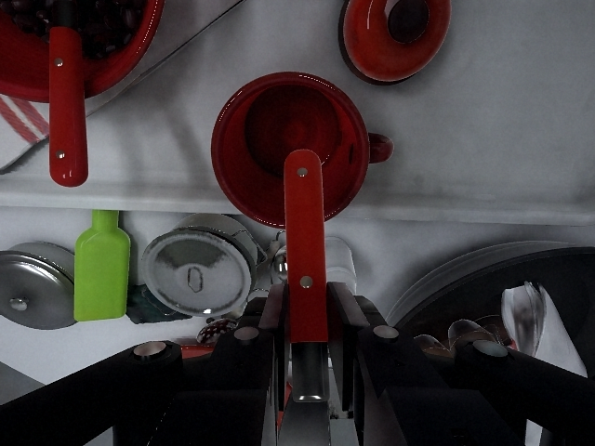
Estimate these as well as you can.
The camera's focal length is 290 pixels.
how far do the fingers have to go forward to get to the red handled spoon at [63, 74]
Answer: That'd be 6.1cm.
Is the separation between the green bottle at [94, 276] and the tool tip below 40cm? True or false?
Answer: True
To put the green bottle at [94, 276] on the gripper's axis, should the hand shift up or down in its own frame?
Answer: Go down.
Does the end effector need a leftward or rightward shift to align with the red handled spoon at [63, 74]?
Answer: I'm going with left.
